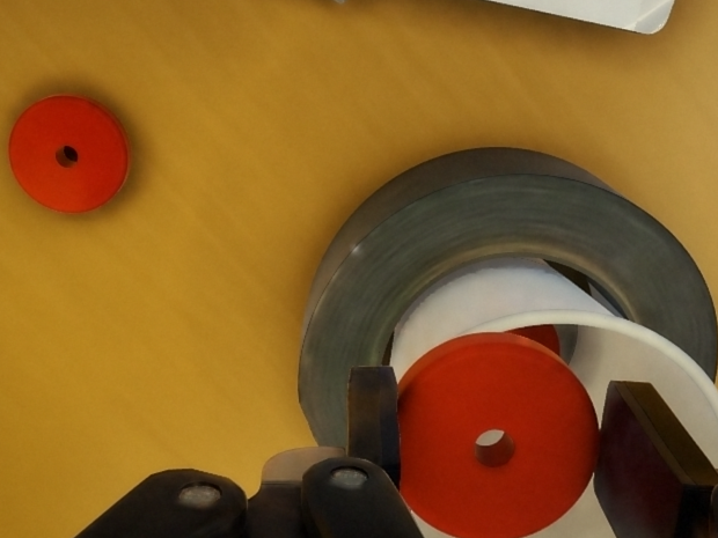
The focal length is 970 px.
the red token at pixel (441, 444) observed depth	16.5 cm
farther from lens, the black tape roll at pixel (558, 218) or the spot at (177, 333)	The spot at (177, 333)
the spot at (263, 509) camera distance	12.3 cm
the spot at (231, 234) camera range	31.9 cm
far object the spot at (500, 329) vs the spot at (691, 2)	The spot at (691, 2)
range to the spot at (323, 110)	30.7 cm
